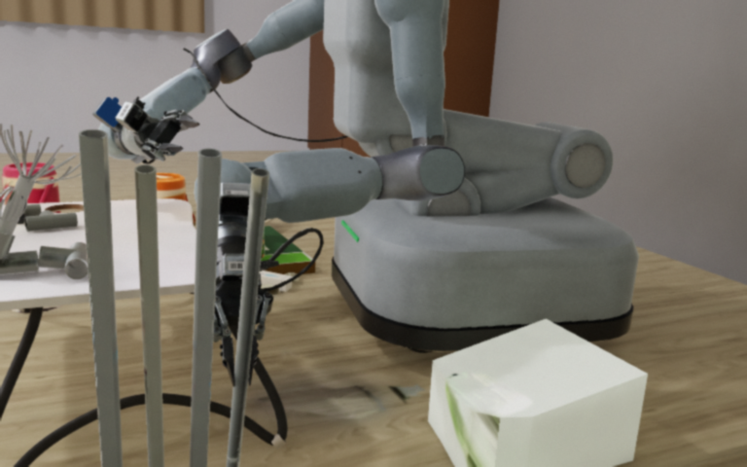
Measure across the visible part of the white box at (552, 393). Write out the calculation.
Physical size ~ 32.5 cm
Endpoints: (429, 393), (644, 393)
Size in pixels = 644 - 429 = 215 px
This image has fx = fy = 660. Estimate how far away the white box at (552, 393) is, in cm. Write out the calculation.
Depth = focal length * physical size / size in pixels = 660 * 32.5 / 215 = 99.8 cm
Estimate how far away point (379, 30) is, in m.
1.196
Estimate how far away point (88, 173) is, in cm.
58.3
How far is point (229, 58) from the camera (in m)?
1.551
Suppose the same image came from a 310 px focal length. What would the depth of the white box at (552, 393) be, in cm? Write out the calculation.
Depth = focal length * physical size / size in pixels = 310 * 32.5 / 215 = 46.9 cm
